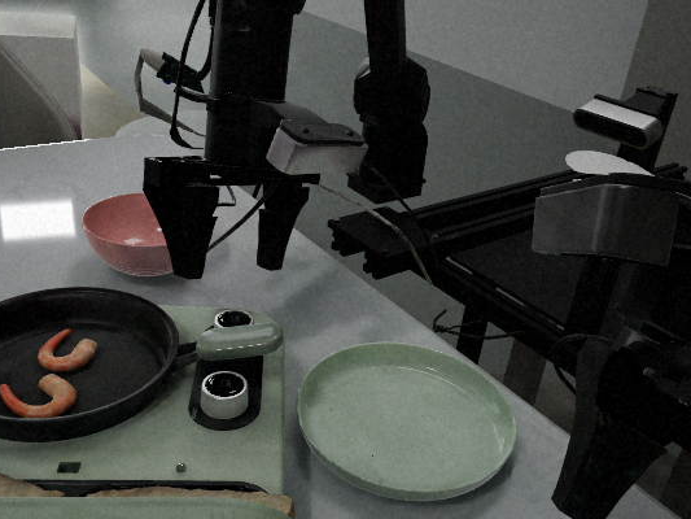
1. Which has the lower depth value, pixel (416,271) or the shrimp at pixel (65,362)?
The shrimp at pixel (65,362).
2. i need the depth for pixel (427,386)
(Unit: millimeters)
627 millimetres.
3. If you measured from the camera, how much farther would pixel (383,225) be than pixel (21,449) (millimeters)?
544 millimetres.
4. What's the distance to the light green plate at pixel (346,419) from the camera position (millimeters)?
577 millimetres.
5. what's the real distance the shrimp at pixel (65,362) to the light green plate at pixel (346,419)
(Unit: millimeters)
224 millimetres.
6. I want to know how far pixel (582,197) is from the camera. (Unit: millimeters)
224 millimetres.
